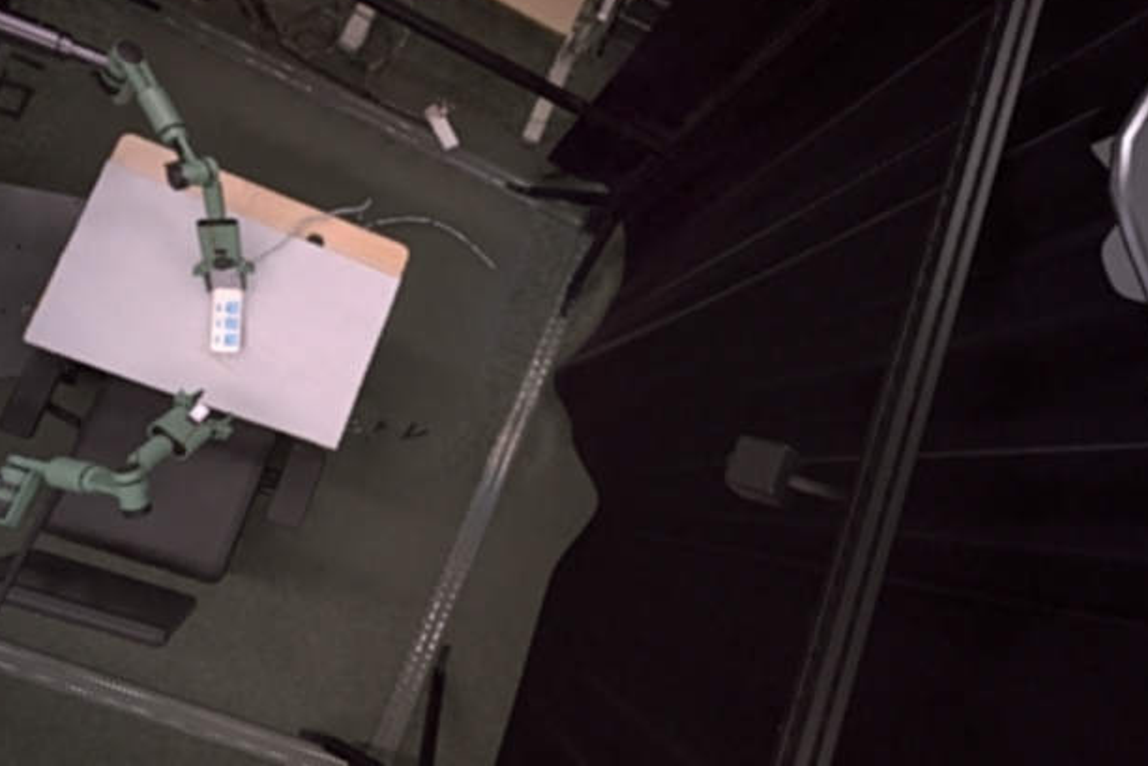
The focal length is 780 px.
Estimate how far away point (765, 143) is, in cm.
212.9
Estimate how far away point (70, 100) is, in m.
2.616
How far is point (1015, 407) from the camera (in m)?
1.039
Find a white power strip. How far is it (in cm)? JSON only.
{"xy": [227, 309], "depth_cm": 200.7}
